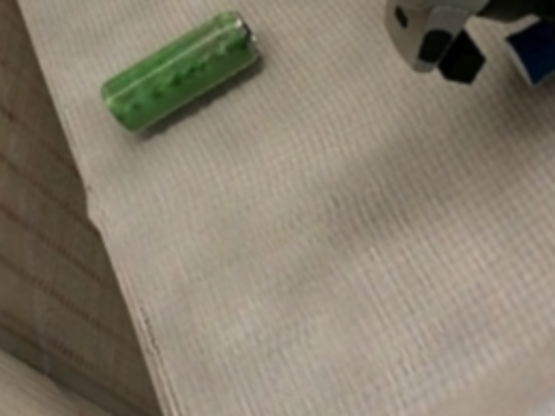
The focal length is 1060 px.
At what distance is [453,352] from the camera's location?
0.783 metres

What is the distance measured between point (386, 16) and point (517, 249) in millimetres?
209

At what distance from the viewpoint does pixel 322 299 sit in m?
0.865

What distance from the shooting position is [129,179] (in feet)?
3.424

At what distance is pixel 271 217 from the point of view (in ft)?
3.079

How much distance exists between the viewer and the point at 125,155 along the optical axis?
106.4 centimetres

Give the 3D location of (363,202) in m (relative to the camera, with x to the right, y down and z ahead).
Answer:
(0.073, -0.004, 0.900)

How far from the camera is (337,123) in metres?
0.964

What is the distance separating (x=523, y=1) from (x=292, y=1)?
0.354 m

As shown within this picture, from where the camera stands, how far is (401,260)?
2.791 ft

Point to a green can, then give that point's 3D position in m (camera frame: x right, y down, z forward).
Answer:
[170,78], at (-0.097, -0.121, 1.027)

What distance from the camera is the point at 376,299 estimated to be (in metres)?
0.841

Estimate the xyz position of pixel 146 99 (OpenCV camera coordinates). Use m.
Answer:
(-0.118, -0.101, 1.033)
